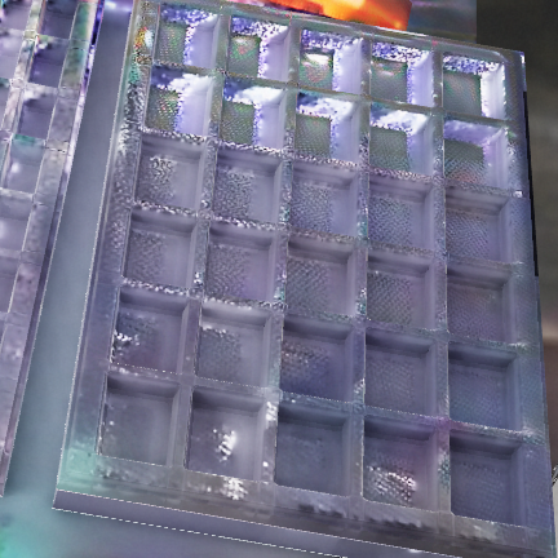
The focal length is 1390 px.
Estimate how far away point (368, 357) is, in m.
1.074
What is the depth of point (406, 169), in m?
1.184
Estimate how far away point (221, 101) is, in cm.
117.7
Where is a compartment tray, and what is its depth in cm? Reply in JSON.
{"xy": [322, 389], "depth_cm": 105.3}
